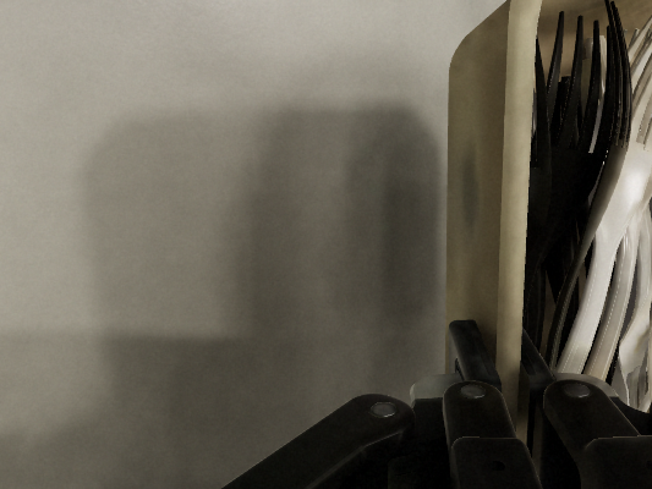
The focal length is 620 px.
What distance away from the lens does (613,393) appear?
129 millimetres

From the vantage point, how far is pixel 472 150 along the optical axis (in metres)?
0.156

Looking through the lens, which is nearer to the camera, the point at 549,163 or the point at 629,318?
the point at 549,163

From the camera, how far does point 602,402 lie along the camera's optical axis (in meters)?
0.115

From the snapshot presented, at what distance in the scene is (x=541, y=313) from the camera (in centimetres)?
19.2

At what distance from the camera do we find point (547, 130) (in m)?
0.161

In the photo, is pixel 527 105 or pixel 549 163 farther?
pixel 549 163

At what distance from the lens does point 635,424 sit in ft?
0.387

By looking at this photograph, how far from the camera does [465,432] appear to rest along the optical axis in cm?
10.8

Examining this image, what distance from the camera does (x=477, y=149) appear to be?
0.500 ft

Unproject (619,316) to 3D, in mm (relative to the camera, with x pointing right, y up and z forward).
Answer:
(91, -22, 190)

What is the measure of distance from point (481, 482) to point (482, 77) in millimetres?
95

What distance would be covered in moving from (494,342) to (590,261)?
56 mm

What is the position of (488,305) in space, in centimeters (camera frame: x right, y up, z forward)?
(4.1, -1.5, 15.4)

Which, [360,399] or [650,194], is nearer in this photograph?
[360,399]

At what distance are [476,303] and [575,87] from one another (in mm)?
64

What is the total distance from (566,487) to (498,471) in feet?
0.131
